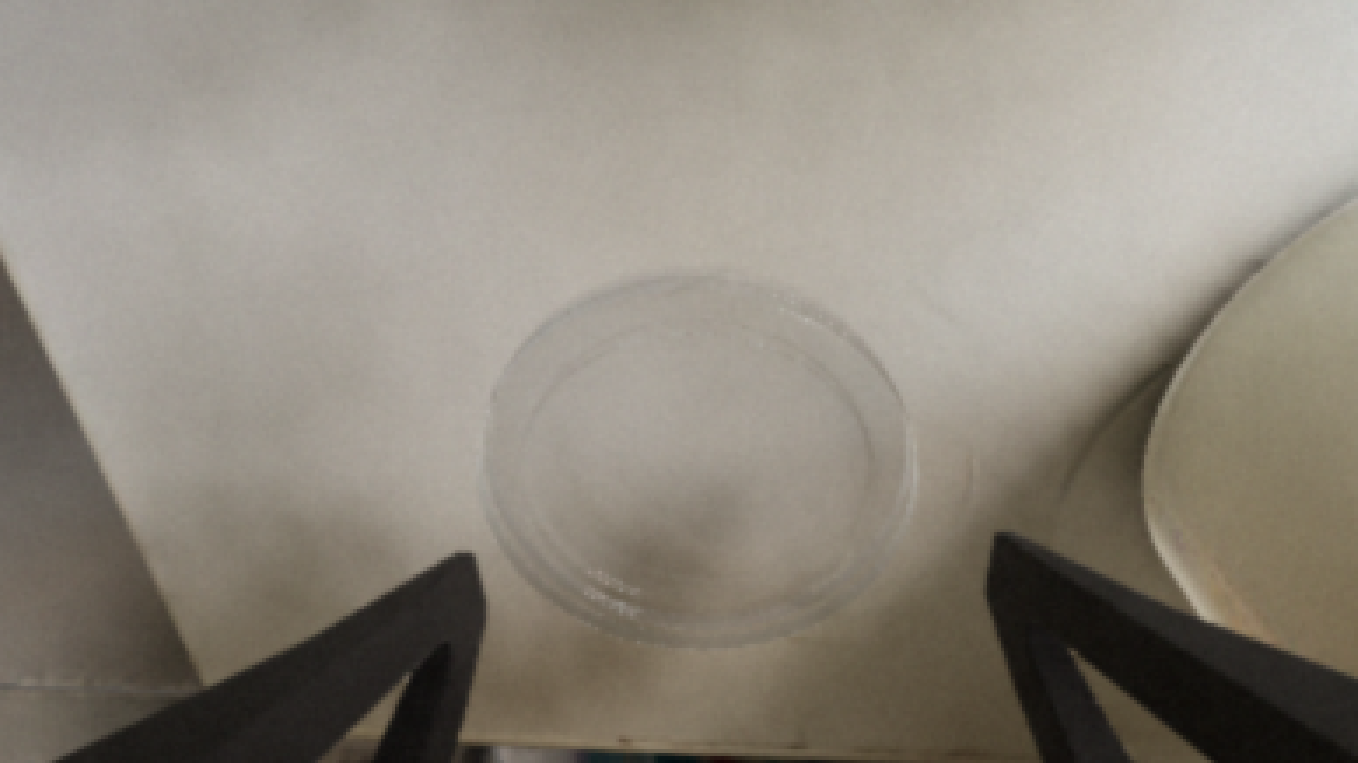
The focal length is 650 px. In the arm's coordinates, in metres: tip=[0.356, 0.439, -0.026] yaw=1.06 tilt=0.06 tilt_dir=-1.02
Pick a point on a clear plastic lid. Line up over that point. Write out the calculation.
Clear plastic lid: pixel (673, 432)
Going straight down, the gripper lands at: (732, 395)
Gap right in the image ~ -0.016 m
Gap up in the image ~ -0.011 m
Image right, in the arm's axes = (cos(yaw), sin(yaw)) = (cos(1.06), sin(1.06)) = (0.489, 0.872)
Image up, in the arm's axes = (-sin(yaw), cos(yaw)) = (-0.872, 0.489)
Move = gap right * image right + gap up * image up = -0.016 * (0.489, 0.872) + (-0.011) * (-0.872, 0.489) = (0.002, -0.019) m
New position = tip + move = (0.356, 0.439) + (0.002, -0.019) = (0.358, 0.420) m
Length of the move = sqrt(0.002**2 + (-0.019)**2) = 0.019 m
Lined up to begin with (within 0.02 m)? 0.019 < 0.02, so yes
